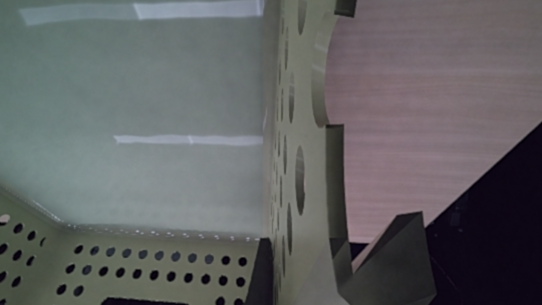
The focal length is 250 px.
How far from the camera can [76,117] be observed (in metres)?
0.116

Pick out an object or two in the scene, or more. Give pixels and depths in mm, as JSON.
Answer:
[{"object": "light green plastic basket", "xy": [151, 56], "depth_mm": 89}]

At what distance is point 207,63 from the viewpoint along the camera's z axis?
90 millimetres

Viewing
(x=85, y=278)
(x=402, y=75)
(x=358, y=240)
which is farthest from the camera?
(x=358, y=240)

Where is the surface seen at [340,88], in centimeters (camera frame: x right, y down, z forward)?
(4.5, -4.2, 16.3)

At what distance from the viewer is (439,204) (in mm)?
274

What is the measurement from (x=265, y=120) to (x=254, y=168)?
0.039 metres

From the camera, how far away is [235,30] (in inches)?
3.16

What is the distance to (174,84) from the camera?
9.8 cm

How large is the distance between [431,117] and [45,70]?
22.0 cm

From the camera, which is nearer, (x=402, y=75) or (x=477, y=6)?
(x=477, y=6)

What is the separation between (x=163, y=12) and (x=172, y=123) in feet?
0.172

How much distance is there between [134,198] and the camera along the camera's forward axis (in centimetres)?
17.9

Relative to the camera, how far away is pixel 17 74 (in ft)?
0.318

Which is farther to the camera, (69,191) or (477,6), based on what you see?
(69,191)

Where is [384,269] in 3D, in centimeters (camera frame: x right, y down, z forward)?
(0.9, 0.9, 2.0)

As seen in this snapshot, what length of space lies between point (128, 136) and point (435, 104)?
190mm

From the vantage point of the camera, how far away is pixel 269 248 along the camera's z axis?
4.18 inches
